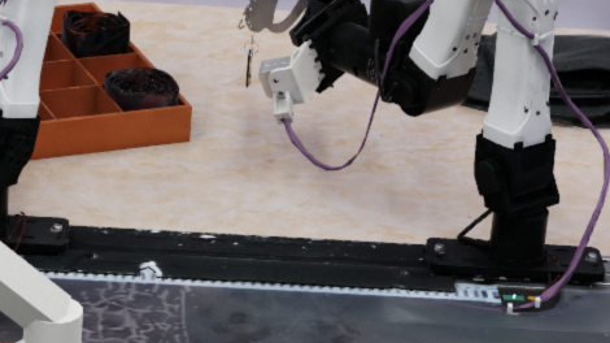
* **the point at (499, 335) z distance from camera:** 2.9 meters
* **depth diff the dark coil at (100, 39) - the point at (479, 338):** 0.5 meters
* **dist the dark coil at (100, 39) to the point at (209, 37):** 0.3 meters
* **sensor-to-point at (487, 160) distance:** 3.0 meters
